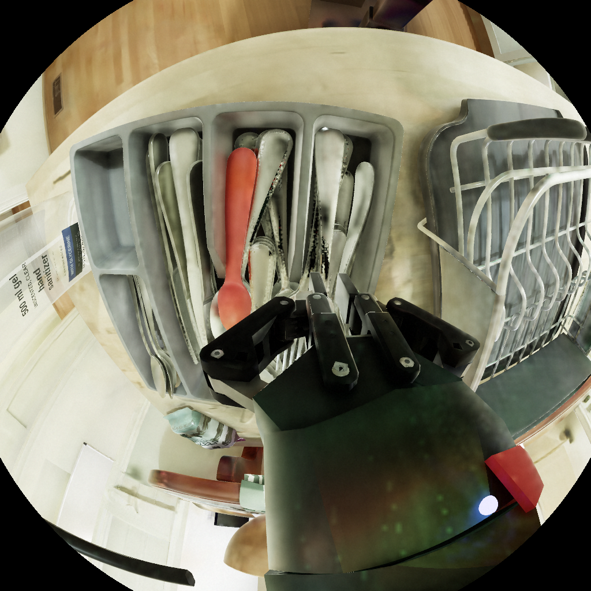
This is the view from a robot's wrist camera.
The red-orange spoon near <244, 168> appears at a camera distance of 15 centimetres.
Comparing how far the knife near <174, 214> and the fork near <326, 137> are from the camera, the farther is the knife.
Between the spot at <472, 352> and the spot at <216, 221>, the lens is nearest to the spot at <472, 352>.
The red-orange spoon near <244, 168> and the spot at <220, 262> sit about 7 centimetres from each other.
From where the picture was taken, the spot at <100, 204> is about 15 centimetres away.
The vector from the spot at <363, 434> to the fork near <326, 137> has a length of 17 centimetres.
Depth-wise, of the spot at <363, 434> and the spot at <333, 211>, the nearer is the spot at <363, 434>.
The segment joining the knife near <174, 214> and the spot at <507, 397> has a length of 45 centimetres.
